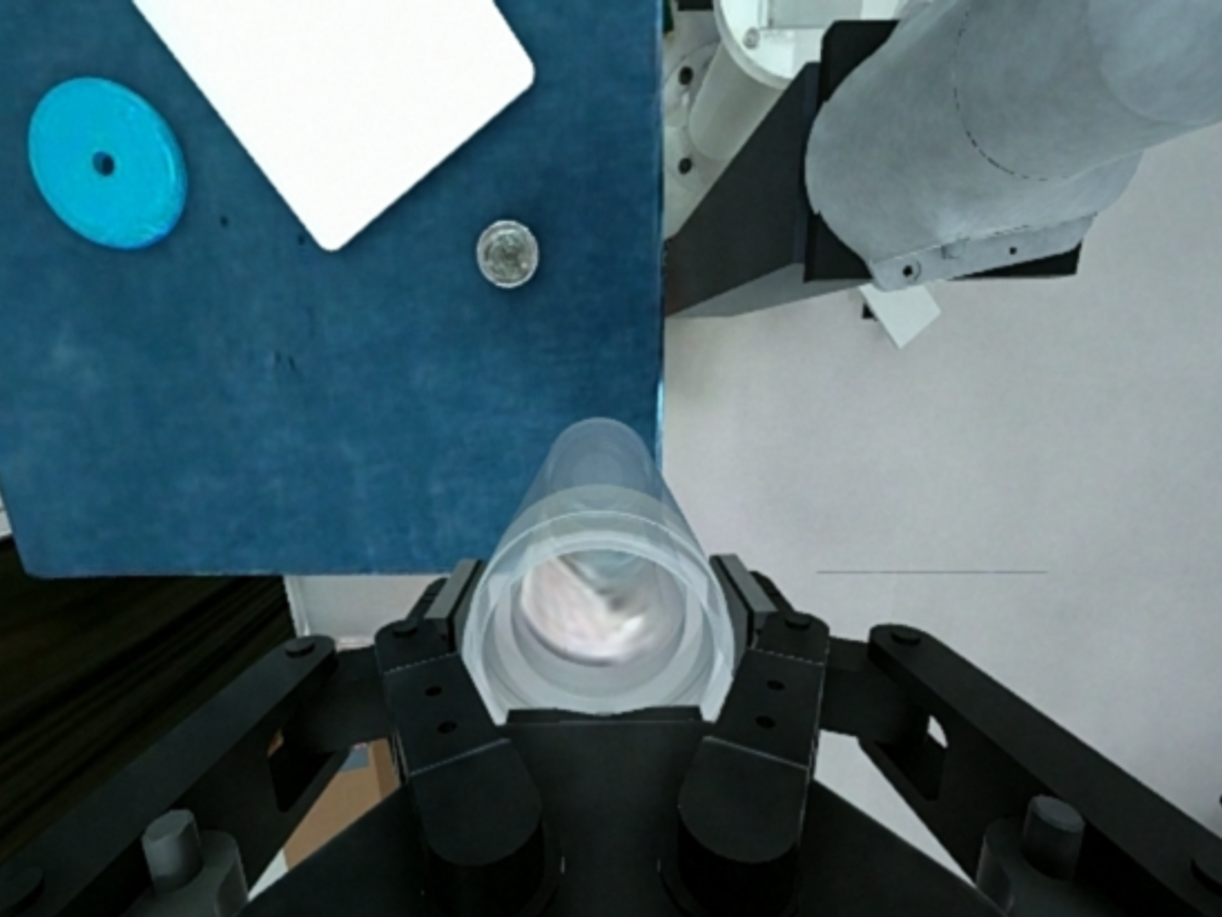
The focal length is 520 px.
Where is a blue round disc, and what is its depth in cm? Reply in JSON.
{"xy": [97, 105], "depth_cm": 38.5}
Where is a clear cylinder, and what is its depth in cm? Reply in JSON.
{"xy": [612, 474], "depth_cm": 15.9}
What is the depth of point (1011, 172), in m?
0.267
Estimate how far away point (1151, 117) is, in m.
0.203
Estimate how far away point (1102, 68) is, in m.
0.197
